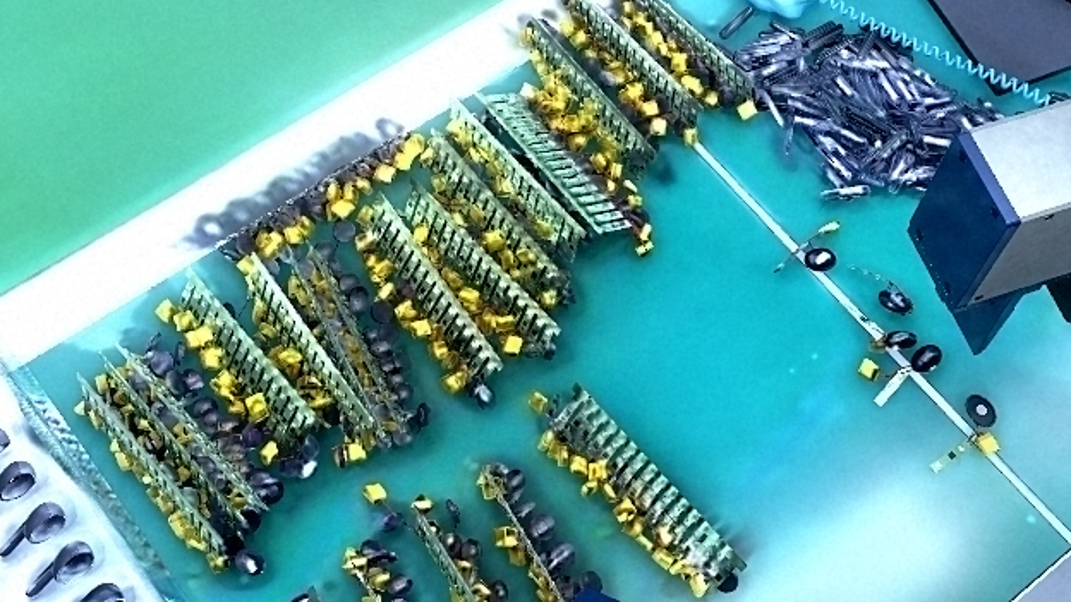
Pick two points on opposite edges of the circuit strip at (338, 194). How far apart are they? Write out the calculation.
Real size ~ 12.8 cm
Edges: (230, 261), (423, 142)
Size in pixels = sqrt((423 - 230)**2 + (261 - 142)**2) = 227 px
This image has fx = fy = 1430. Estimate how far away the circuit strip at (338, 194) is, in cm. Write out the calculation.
Distance from the camera = focal length * real size / size in pixels = 1430 * 12.8 / 227 = 80.6 cm
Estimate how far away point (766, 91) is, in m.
0.862
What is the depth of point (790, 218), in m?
0.816
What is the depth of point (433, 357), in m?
0.754
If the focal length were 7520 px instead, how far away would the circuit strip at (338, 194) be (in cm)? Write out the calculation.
Distance from the camera = focal length * real size / size in pixels = 7520 * 12.8 / 227 = 424.0 cm
